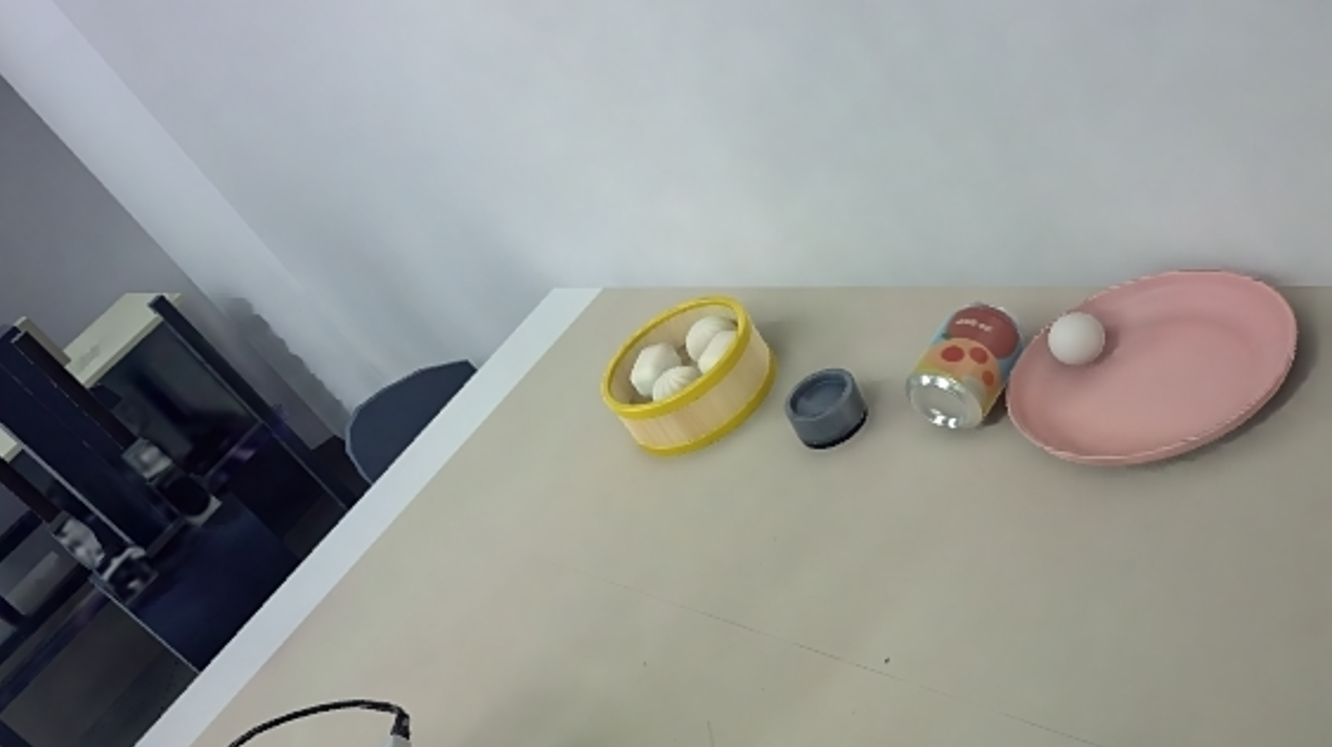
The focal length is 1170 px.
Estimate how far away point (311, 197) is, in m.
1.95
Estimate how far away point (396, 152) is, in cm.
162.3
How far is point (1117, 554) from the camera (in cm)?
76.5
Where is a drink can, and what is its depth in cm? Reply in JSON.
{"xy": [938, 381], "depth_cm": 90.2}
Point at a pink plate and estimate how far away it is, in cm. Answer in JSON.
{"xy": [1177, 372], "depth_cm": 84.6}
